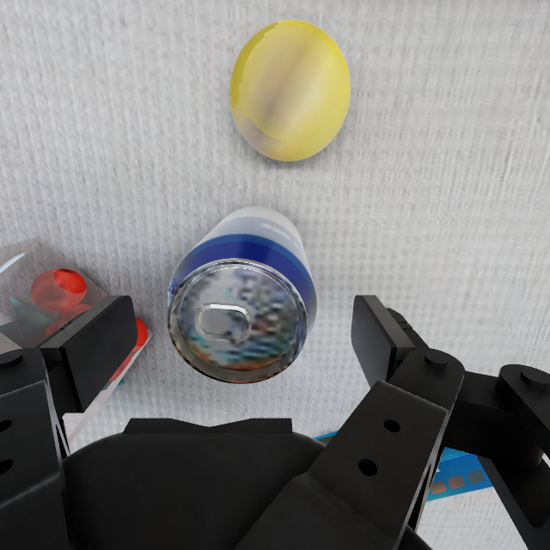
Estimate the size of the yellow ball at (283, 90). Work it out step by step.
Physical span ≈ 5.9 cm
Edges: (229, 90), (350, 90)
Apparent span = 350 − 229 = 121 px
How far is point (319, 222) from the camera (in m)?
0.212
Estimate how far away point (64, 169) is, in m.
0.200
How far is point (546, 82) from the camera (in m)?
0.182
